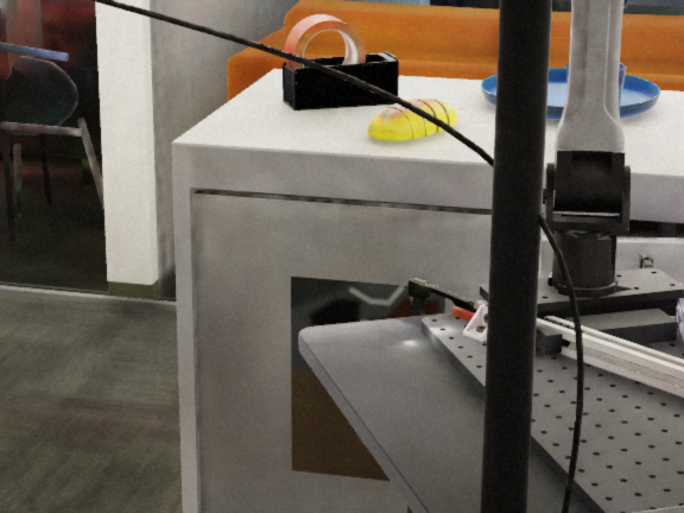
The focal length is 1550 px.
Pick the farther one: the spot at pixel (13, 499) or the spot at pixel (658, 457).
spot at pixel (13, 499)

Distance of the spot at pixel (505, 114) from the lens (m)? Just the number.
0.99

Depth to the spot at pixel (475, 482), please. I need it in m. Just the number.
1.26

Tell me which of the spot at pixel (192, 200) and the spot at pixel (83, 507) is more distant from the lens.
spot at pixel (83, 507)

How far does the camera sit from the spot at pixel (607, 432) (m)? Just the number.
1.32

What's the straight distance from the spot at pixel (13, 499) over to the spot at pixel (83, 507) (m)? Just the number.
0.16

